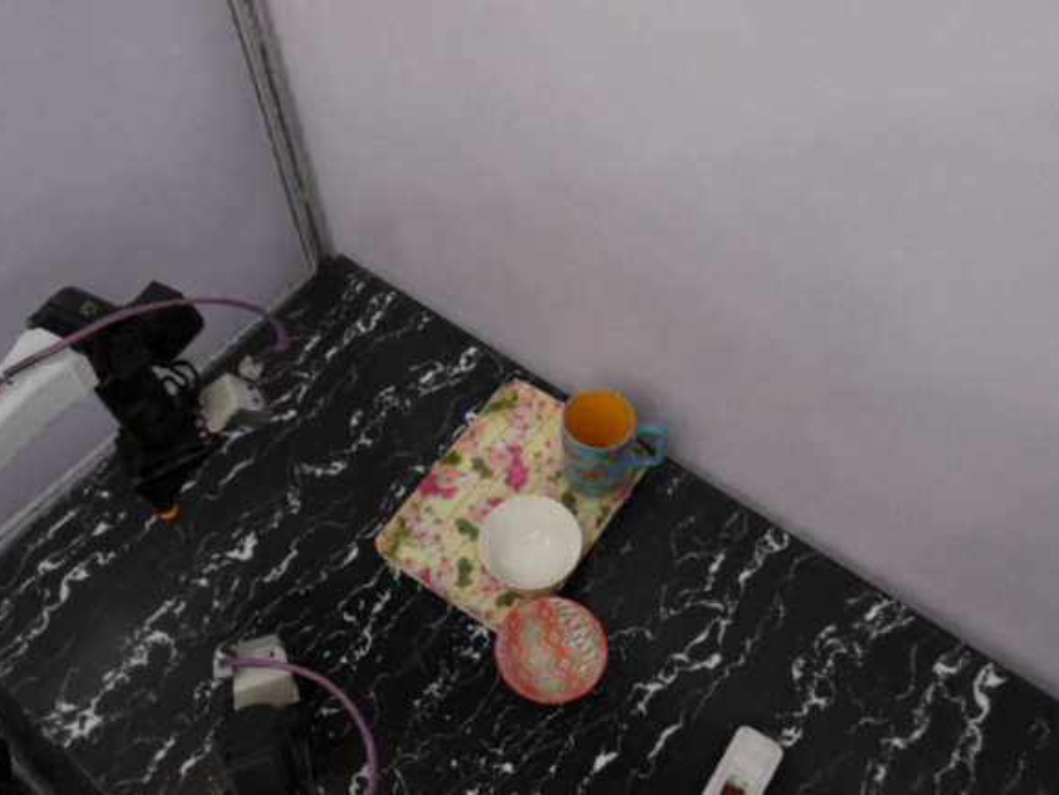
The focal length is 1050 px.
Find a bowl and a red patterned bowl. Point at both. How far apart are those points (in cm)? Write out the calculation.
Bowl: pixel (534, 560), depth ≈ 120.9 cm
Red patterned bowl: pixel (539, 652), depth ≈ 114.9 cm
Gap across the image ≈ 9.1 cm
Depth gap = 120.9 − 114.9 = 6.0 cm
Straight-line distance = √(gap across the image² + depth gap²) = √(9.1² + 6.0²) = 10.9 cm
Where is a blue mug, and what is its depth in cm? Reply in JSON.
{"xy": [594, 416], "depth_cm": 125.0}
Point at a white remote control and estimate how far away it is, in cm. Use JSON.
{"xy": [756, 766], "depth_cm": 105.2}
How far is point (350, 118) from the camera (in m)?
1.261
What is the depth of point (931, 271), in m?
0.841
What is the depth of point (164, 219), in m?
1.293
